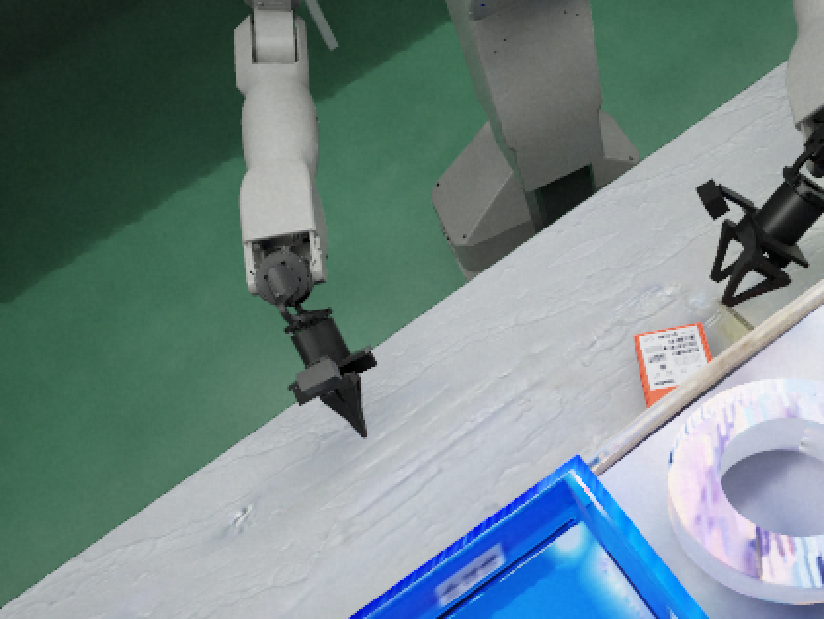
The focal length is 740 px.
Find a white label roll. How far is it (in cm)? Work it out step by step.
Position in the image: (774, 412)
Opposite edges: (799, 378), (799, 604)
Size in pixels = 604 - 378 = 226 px
True size ≈ 14.0 cm
Depth = focal length * true size / size in pixels = 740 * 14.0 / 226 = 45.8 cm
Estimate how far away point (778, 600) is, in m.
0.473
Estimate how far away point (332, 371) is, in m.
0.830
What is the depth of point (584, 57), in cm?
118.4
